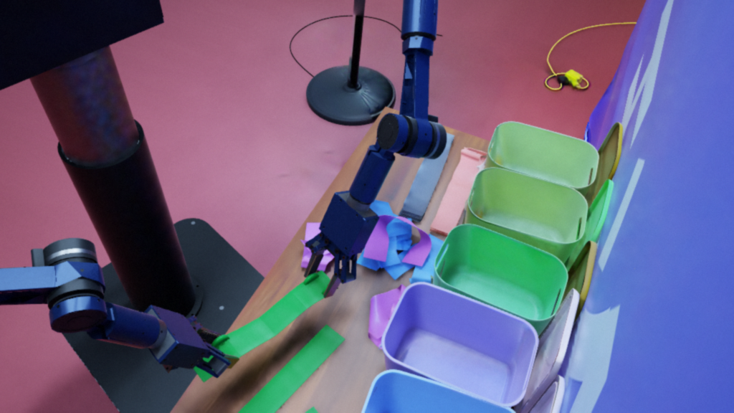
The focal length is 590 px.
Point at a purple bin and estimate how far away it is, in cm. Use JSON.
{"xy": [443, 339], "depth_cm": 115.9}
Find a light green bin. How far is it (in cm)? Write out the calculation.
Pixel: (535, 145)
Endpoints: (489, 144), (596, 170)
Size in the image = √((596 − 489)² + (170 − 144)²) = 110 px
True size ≈ 24.9 cm
Distance = focal length × true size ÷ size in the image = 590 × 24.9 ÷ 110 = 133.6 cm
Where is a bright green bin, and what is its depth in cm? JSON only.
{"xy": [483, 272], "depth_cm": 126.0}
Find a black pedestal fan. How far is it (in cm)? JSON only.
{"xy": [330, 97], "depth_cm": 271.5}
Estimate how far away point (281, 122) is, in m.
2.653
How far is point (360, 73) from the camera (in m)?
2.849
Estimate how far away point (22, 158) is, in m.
2.440
